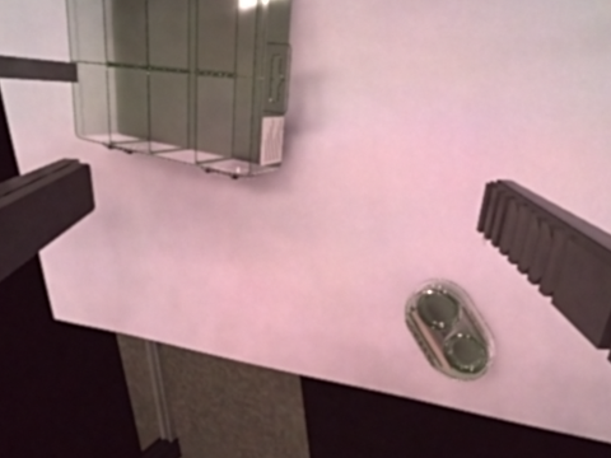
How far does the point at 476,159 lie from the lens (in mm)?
236

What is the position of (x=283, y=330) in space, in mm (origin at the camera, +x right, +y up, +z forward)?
(-18, -81, 346)

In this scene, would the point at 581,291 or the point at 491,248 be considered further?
the point at 491,248

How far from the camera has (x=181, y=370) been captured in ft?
4.942

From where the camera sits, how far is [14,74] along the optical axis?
0.764ft

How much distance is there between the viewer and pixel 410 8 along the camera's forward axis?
232 mm

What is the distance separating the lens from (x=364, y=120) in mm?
264

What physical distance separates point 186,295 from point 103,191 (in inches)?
5.56

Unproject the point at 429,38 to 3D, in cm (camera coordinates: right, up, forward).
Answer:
(7.1, 10.9, 23.1)

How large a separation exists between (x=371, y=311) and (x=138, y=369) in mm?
1592

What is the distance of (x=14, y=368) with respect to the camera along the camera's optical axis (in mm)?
1202

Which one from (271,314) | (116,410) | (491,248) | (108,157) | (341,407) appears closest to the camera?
(491,248)

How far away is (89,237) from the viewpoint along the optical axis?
1.513 feet

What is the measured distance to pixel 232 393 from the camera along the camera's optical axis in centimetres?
139.1

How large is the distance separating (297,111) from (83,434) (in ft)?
4.860

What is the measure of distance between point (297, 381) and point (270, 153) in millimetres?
1056

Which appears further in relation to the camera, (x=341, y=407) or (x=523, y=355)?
(x=341, y=407)
